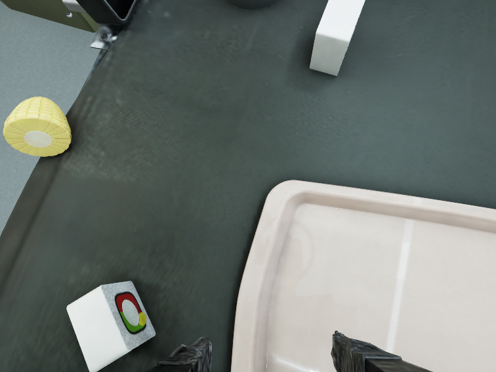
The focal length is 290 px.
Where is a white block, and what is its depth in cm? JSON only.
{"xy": [107, 319], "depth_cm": 15.0}
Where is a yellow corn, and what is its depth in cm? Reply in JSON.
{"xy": [52, 128], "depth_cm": 19.8}
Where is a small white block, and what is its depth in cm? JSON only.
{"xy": [333, 40], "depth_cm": 18.2}
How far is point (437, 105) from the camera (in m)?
0.201
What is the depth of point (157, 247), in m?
0.195
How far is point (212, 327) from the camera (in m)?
0.179
